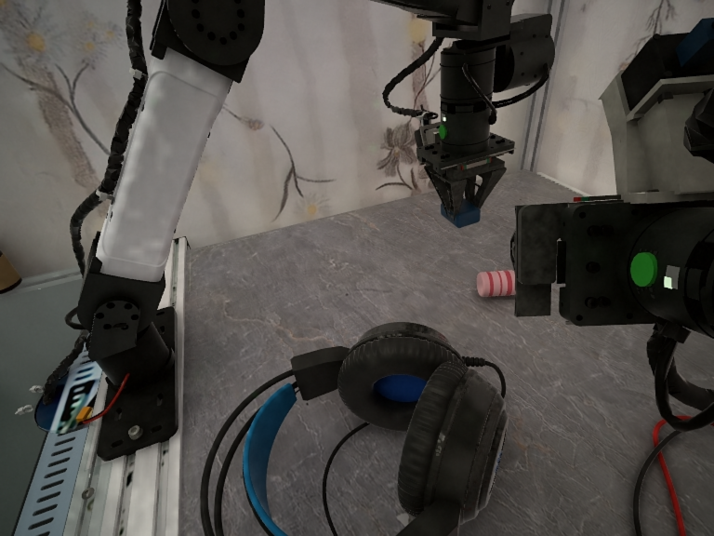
Query: Which of the two, the black headphones at column 409, row 395 or the striped bottle at column 487, row 284, is further from the camera?
Result: The striped bottle.
Query: For this image, determine the depth of the surface at column 513, row 497.
Result: 12.0 inches.
Query: Need depth of the surface at column 292, row 314 from the camera.
Result: 19.9 inches.
